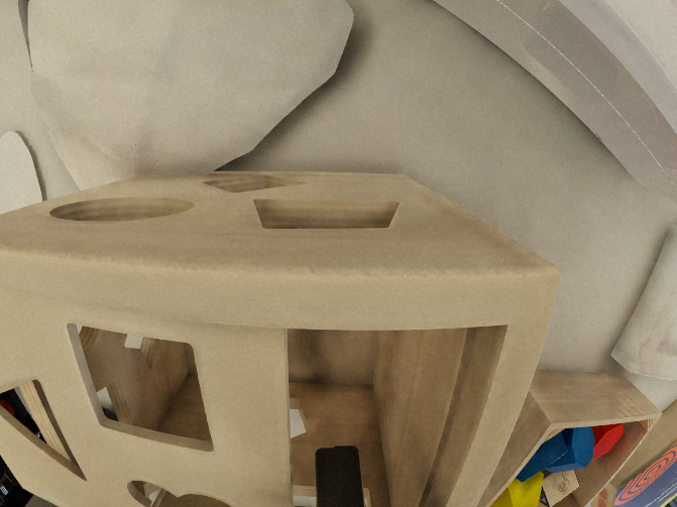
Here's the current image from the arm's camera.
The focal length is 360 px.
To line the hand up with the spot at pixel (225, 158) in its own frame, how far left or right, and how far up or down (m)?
left: 0.051 and up: 0.079
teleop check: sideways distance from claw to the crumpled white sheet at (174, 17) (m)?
left: 0.062
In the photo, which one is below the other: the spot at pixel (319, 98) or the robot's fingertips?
the robot's fingertips
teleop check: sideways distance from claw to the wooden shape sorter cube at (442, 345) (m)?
right: 0.026
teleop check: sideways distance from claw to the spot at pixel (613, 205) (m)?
right: 0.190
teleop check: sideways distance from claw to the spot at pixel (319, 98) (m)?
left: 0.005
